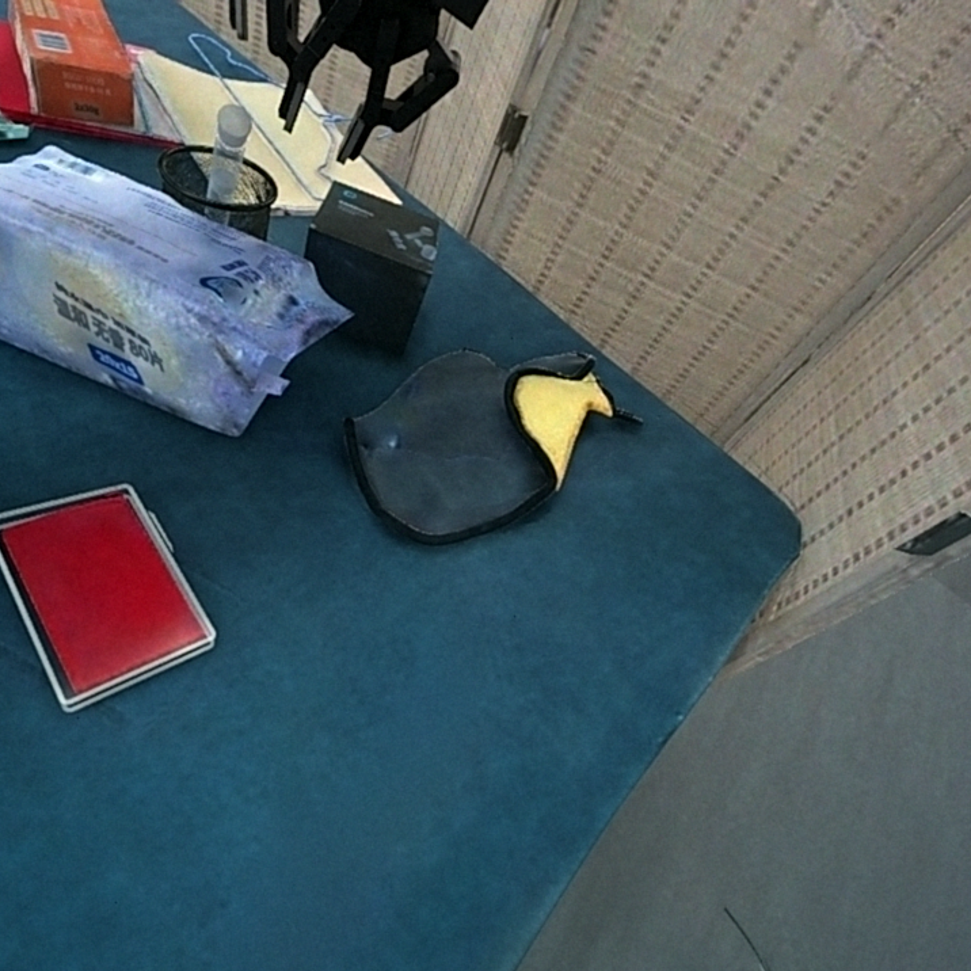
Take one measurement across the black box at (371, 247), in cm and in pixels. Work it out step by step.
True size ≈ 13.2 cm
Opposite edges: (340, 334), (389, 200)
Size in pixels = √((389 - 340)² + (334 - 200)²) = 143 px
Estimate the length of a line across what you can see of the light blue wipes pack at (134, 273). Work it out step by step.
True size ≈ 13.9 cm
Opposite edges: (89, 378), (168, 196)
Size in pixels = √((168 - 89)² + (378 - 196)²) = 198 px
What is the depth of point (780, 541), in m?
0.608
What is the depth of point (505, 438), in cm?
54.8
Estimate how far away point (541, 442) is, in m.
0.539
